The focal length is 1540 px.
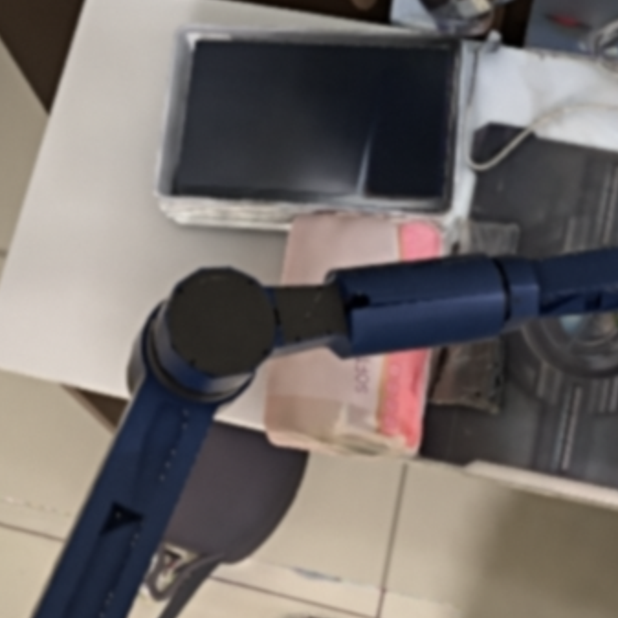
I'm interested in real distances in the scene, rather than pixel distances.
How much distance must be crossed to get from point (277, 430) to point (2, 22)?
0.672 meters

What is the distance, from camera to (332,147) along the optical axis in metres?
1.397

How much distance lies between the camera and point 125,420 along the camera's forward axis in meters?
0.997

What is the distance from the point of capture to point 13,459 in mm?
2266

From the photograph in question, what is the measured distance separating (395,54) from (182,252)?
0.271 meters

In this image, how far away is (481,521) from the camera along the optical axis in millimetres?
2185

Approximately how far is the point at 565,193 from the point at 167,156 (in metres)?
0.368

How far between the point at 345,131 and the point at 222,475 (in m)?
0.785

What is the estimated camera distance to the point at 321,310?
0.987m

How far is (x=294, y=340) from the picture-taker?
0.977 m

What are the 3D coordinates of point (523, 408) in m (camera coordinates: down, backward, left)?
(0.087, -1.390, -0.188)

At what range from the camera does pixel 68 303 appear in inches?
57.35

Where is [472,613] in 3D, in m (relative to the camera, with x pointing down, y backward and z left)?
(0.415, -2.153, -0.221)

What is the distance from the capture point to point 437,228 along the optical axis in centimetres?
137.4

